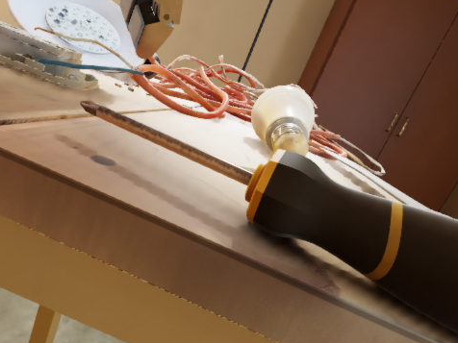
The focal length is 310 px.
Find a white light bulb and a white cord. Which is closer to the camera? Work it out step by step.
White light bulb: pixel (289, 125), depth ≈ 24.4 cm
White cord: pixel (246, 92), depth ≈ 46.5 cm
Comparison: 24.4 < 46.5
Closer to the camera: white light bulb
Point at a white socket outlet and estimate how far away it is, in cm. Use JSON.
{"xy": [9, 44], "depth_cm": 19.3}
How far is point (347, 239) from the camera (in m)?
0.09
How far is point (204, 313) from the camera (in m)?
0.12
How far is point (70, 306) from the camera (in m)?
0.13
